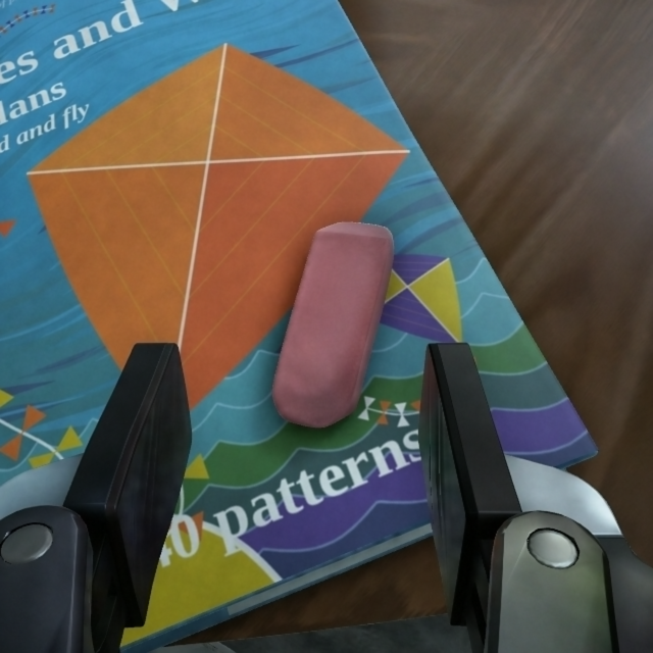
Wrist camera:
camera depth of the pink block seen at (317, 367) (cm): 15.6
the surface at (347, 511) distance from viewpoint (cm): 15.1
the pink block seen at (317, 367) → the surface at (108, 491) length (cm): 8.2
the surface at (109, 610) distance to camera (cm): 7.9
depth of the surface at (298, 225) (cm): 18.3
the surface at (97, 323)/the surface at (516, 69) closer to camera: surface at (97, 323)
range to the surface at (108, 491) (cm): 7.8
